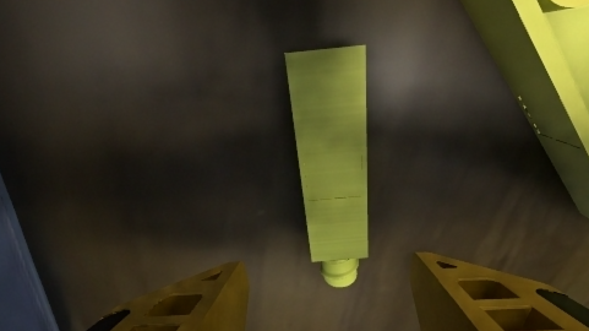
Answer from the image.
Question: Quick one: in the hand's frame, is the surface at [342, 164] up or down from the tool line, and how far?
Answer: Up: 1.9 cm.

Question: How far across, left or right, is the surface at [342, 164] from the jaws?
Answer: Right: 0.8 cm.

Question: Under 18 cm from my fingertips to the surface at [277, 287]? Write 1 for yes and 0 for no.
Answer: 1

